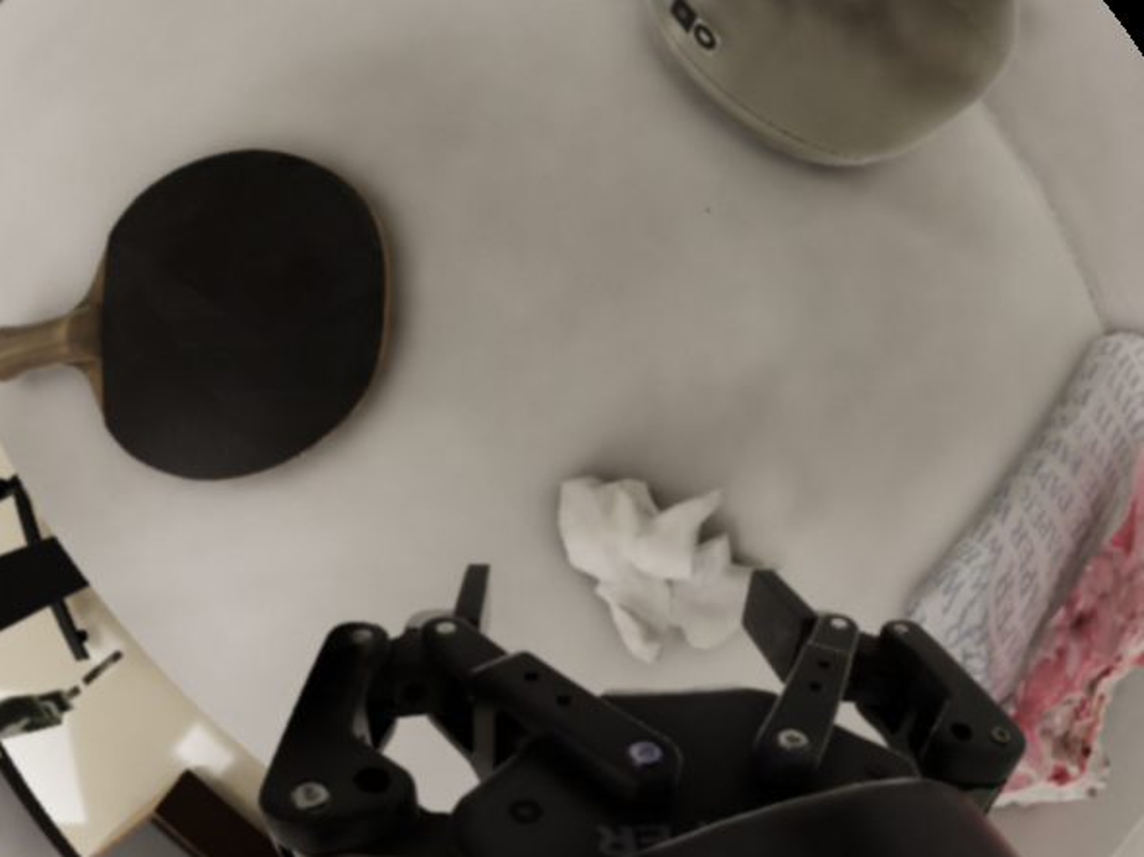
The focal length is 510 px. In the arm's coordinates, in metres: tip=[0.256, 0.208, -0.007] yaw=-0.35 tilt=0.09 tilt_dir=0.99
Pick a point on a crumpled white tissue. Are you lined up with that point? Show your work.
Crumpled white tissue: at (660, 598)
Going straight down, the gripper lands at: (604, 554)
Offset right in the image ≈ 0.025 m
Offset up in the image ≈ -0.018 m
Image right, in the arm's axes = (cos(yaw), sin(yaw)) = (cos(-0.35), sin(-0.35)) = (0.939, -0.343)
Image up, in the arm's axes = (-sin(yaw), cos(yaw)) = (0.343, 0.939)
Move = offset right × image right + offset up × image up = 0.025 × (0.939, -0.343) + (-0.018) × (0.343, 0.939) = (0.017, -0.025) m
Goal = tip + move = (0.256, 0.208) + (0.017, -0.025) = (0.273, 0.183) m
Distance to move = √(0.017² + (-0.025)²) = 0.030 m
Lined up (within 0.02 m)? 0.030 ≥ 0.02, so no
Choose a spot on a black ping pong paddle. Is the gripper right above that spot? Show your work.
Black ping pong paddle: at (173, 315)
Going straight down, the gripper lands at: (604, 554)
Offset right in the image ≈ -0.193 m
Offset up in the image ≈ 0.096 m
Image right, in the arm's axes = (cos(yaw), sin(yaw)) = (cos(-0.35), sin(-0.35)) = (0.939, -0.343)
Image up, in the arm's axes = (-sin(yaw), cos(yaw)) = (0.343, 0.939)
Move = offset right × image right + offset up × image up = -0.193 × (0.939, -0.343) + 0.096 × (0.343, 0.939) = (-0.148, 0.156) m
Goal = tip + move = (0.256, 0.208) + (-0.148, 0.156) = (0.108, 0.364) m
Distance to move = √((-0.148)² + 0.156²) = 0.215 m
Lined up (within 0.02 m)? 0.215 ≥ 0.02, so no
